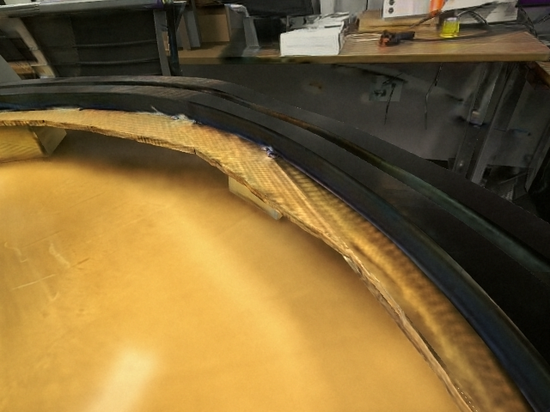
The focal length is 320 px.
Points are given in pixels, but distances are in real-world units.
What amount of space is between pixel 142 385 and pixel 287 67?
6.535ft

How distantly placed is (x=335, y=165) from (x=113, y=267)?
17.9 centimetres

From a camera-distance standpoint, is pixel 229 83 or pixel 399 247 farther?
pixel 229 83

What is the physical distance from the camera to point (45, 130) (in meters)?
0.403

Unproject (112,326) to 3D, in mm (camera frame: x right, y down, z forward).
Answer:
(-101, 75, 197)

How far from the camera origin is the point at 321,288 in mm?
206

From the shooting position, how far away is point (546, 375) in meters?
0.091

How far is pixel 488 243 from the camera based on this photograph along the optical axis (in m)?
0.133

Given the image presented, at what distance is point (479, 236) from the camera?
0.448ft

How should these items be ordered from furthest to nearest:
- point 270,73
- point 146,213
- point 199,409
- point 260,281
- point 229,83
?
point 270,73, point 229,83, point 146,213, point 260,281, point 199,409

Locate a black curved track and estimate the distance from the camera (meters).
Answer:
(450,260), 0.125 meters

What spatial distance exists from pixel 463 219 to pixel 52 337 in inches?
9.63

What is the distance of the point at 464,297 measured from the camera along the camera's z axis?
12.2cm

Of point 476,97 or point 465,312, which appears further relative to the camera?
point 476,97

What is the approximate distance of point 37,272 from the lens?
0.789 ft

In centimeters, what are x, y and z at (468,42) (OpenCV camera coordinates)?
(68.6, -58.0, 113.0)

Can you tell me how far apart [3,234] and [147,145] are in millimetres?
176

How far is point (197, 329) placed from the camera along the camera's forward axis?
0.191 m
